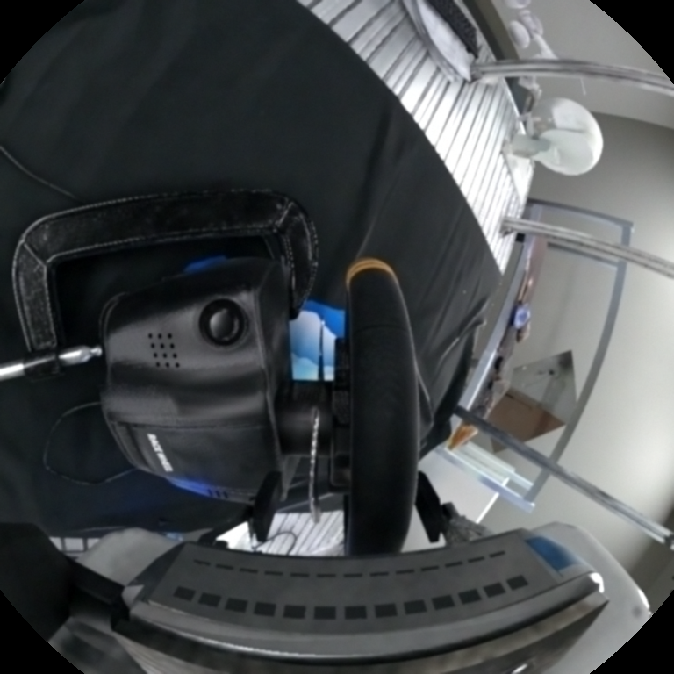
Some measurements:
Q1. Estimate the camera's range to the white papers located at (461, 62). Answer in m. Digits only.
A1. 0.363

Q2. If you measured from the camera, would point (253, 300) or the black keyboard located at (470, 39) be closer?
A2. point (253, 300)

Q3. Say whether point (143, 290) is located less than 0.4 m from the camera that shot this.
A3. yes

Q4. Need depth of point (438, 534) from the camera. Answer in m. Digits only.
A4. 0.116

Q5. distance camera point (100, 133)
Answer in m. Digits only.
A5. 0.150

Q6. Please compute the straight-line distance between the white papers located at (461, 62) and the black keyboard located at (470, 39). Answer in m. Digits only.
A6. 0.089

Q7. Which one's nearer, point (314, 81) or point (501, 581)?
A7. point (501, 581)

